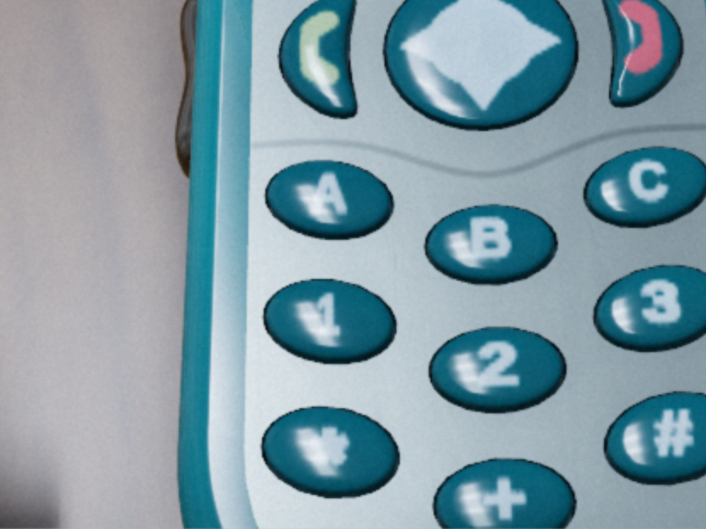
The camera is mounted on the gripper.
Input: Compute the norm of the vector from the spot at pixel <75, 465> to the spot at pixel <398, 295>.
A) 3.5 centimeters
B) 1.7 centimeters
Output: A)
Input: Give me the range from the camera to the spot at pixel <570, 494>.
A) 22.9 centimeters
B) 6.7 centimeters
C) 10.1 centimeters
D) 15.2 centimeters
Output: D)
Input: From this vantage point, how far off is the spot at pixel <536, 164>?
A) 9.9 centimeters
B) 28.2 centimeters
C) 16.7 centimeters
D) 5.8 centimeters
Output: C)
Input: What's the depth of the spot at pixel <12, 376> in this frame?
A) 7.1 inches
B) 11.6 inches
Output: A)
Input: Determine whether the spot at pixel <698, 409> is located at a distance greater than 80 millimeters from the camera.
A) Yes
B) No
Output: A)
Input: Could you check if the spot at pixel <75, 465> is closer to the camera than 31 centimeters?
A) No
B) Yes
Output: B)
